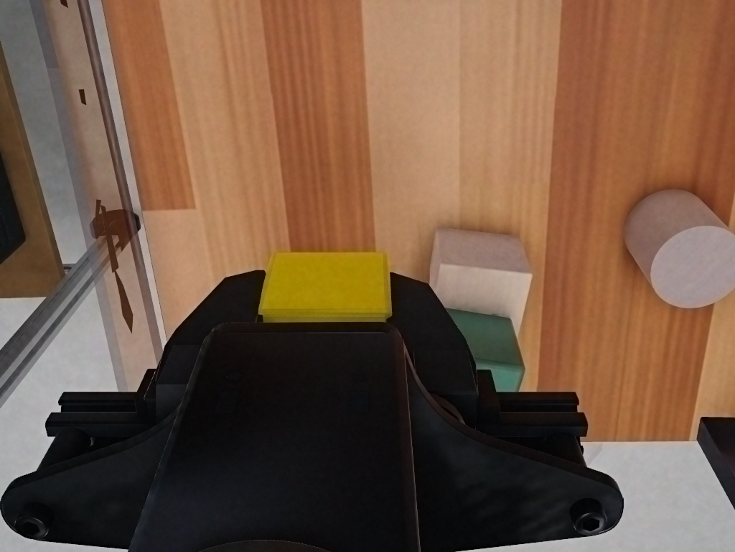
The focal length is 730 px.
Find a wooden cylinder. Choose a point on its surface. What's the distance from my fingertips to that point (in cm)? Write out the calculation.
Where the fingertips would meet: at (329, 313), depth: about 17.8 cm
Wooden cylinder: at (678, 236), depth: about 21.7 cm
Ahead = object depth - fingertip depth = 21.7 - 17.8 = 3.9 cm
Right of the fingertips: about 10.1 cm
Down from the fingertips: about -2.1 cm
Distance = sqrt(ahead^2 + right^2 + down^2) = sqrt(3.9^2 + 10.1^2 + (-2.1)^2) = 11.0 cm
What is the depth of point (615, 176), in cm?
24.0
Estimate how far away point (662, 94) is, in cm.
22.7
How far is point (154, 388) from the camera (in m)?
0.130
